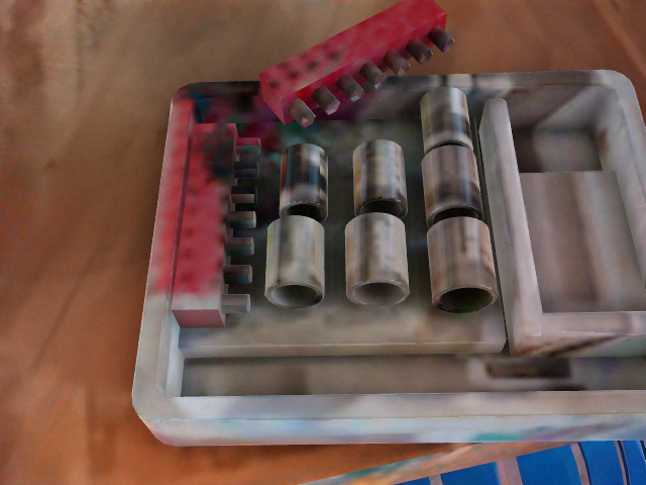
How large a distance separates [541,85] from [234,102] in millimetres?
100

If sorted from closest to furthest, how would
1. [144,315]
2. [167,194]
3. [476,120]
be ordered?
1. [144,315]
2. [167,194]
3. [476,120]

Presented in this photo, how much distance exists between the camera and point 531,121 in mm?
255

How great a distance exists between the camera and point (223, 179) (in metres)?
0.227

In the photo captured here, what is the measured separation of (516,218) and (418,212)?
1.19 inches

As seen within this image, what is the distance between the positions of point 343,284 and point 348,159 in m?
0.046

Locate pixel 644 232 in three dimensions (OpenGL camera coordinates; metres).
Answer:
(0.093, 0.003, -0.216)

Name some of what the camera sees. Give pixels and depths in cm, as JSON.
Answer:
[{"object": "metallic socket", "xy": [385, 195], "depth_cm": 21.7}, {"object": "red bit holder", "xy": [196, 251], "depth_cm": 21.4}]

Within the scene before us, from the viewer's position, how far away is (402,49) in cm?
24.3

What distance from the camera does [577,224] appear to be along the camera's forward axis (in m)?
0.227

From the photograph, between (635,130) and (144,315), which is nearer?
(144,315)

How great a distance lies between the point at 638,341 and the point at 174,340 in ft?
0.421

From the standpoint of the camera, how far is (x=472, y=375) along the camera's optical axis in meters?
0.213

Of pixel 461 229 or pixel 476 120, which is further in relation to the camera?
pixel 476 120

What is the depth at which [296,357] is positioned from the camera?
0.218 m

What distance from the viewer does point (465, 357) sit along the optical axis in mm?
216

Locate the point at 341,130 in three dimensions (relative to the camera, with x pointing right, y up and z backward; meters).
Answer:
(0.006, 0.038, -0.251)

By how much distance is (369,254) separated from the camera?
20.5cm
